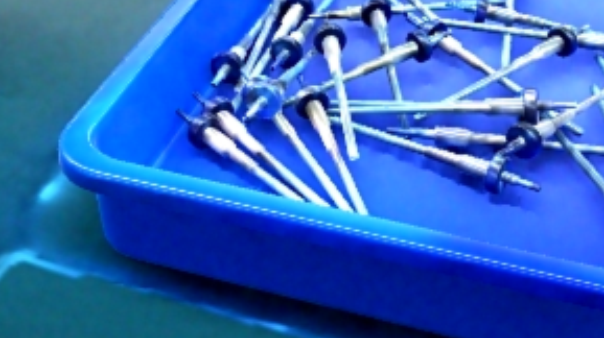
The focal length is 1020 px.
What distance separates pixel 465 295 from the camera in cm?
32.0

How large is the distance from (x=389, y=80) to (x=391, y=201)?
2.86 inches

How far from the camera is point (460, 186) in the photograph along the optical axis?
1.294ft

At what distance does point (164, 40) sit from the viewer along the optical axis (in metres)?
0.39

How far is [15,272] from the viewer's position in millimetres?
355

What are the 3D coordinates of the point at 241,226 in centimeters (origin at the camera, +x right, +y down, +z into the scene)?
(-1.9, 1.8, 31.9)

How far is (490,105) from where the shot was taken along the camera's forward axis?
404mm

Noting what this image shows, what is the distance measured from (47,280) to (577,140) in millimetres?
217

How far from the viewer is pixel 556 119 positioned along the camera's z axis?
0.41 metres

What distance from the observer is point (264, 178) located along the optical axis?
38.6 cm

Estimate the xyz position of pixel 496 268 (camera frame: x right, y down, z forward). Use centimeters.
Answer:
(5.6, 2.9, 29.8)

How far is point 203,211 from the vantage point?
320 millimetres

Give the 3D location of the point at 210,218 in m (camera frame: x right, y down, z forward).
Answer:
(-0.029, 0.015, 0.321)

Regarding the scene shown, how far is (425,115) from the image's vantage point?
42.2cm
